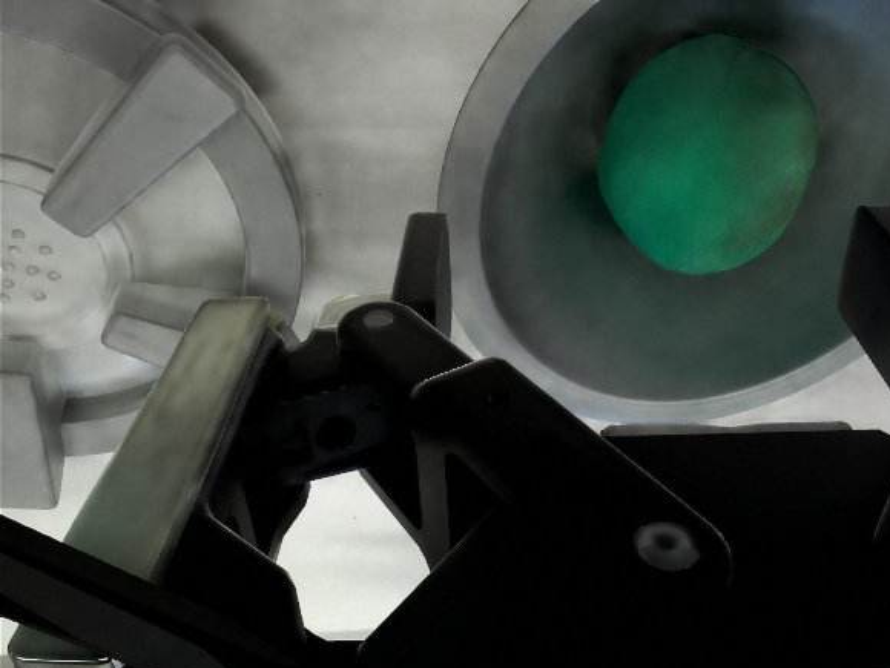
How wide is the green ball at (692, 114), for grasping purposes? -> 6.2 centimeters.
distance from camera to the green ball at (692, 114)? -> 23.1 centimeters.
